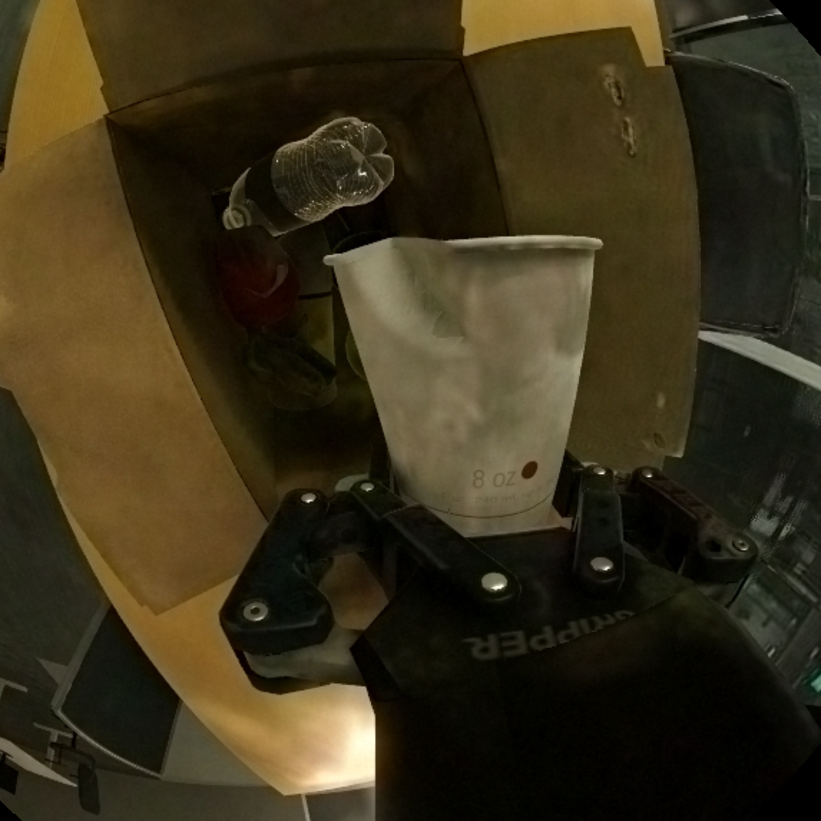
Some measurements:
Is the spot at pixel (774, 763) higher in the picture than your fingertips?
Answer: No
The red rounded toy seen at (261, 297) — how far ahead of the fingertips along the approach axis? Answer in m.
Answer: 0.104 m
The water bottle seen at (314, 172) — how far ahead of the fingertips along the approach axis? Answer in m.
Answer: 0.080 m
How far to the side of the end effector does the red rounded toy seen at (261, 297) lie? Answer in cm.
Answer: Left 11.9 cm
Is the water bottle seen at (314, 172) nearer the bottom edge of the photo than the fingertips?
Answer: No
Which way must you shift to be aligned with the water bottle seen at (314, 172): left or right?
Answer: Left
